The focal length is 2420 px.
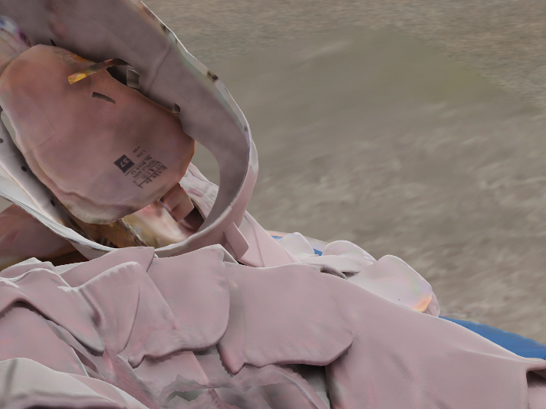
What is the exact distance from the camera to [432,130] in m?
2.632

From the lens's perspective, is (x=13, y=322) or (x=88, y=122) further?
(x=88, y=122)

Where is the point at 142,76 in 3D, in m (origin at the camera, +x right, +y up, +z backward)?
(-0.075, 0.073, -1.384)

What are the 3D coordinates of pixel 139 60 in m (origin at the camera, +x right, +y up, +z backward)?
(-0.076, 0.082, -1.374)

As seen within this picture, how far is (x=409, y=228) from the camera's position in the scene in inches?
91.67

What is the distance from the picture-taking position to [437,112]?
269.4 cm

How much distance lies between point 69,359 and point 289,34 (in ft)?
7.067

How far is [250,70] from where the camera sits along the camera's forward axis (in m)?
2.960

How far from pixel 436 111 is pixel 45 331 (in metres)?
1.750

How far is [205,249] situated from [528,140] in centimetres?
153.8

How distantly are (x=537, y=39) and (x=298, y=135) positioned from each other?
42.0 cm

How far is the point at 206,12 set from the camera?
3.268m

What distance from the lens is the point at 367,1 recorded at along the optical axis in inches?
126.91

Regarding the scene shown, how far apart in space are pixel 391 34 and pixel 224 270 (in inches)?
80.29

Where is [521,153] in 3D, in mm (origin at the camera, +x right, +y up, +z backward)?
(259, 53, -2517)

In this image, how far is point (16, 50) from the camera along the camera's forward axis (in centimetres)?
140.7

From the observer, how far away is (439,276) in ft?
7.202

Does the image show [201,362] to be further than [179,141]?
No

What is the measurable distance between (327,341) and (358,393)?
25 millimetres

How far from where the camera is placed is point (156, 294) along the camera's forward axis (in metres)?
1.007

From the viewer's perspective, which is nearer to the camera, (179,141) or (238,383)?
(238,383)
